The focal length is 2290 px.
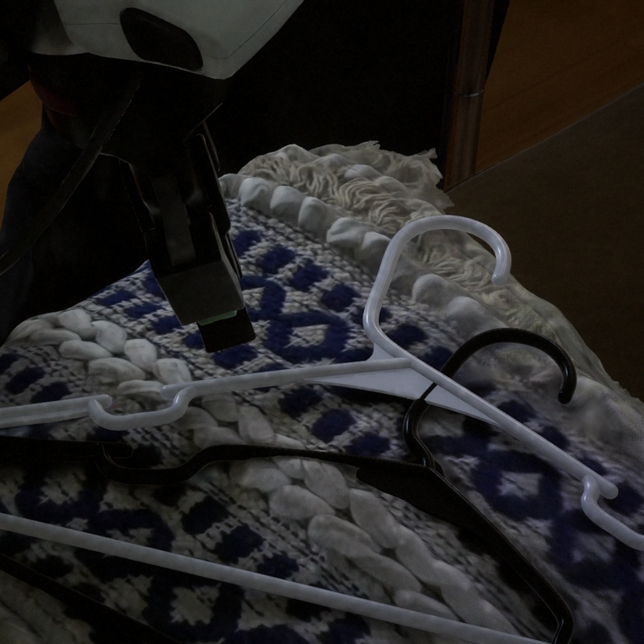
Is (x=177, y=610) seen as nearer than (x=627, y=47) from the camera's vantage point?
Yes

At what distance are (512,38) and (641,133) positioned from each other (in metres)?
0.920

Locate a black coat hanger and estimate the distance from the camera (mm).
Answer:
[394, 475], 959 mm

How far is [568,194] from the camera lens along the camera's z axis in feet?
4.436

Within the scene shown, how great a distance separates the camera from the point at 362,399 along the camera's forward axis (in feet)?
3.271

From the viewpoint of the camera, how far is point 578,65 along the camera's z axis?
2.280m

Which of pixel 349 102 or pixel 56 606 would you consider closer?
pixel 56 606

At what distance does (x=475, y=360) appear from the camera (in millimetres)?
1026

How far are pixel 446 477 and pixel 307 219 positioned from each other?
0.187 metres

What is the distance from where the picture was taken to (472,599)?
0.914 meters

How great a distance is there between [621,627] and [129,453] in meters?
0.218

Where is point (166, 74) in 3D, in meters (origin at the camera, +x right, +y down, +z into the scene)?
(-0.057, -0.091, 0.838)

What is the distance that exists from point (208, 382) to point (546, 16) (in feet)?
4.665

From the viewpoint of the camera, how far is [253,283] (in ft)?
3.506

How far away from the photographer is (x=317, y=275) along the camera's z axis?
3.512 ft

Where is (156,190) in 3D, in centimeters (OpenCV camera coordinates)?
(-6.3, -5.0, 87.2)

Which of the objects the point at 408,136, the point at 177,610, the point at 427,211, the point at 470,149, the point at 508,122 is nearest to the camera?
the point at 177,610

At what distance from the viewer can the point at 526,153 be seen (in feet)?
4.646

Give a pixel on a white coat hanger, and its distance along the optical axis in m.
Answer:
[386,370], 0.999 m
